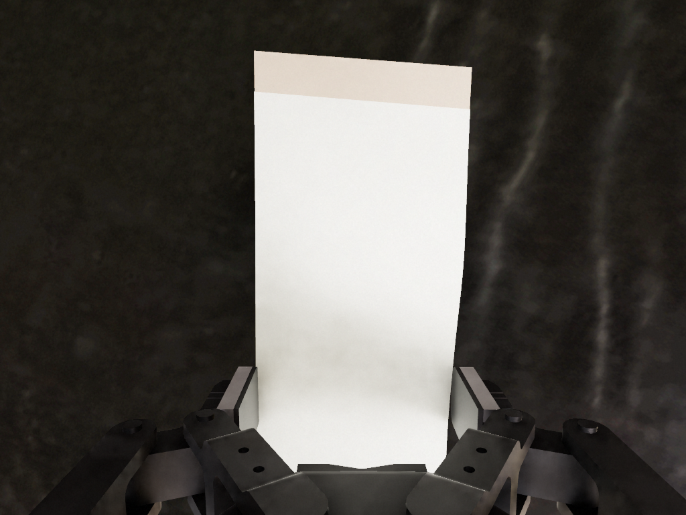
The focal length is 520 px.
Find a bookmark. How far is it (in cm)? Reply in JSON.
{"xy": [367, 226], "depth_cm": 17.9}
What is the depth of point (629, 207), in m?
0.24
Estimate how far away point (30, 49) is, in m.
0.23
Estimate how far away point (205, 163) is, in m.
0.23
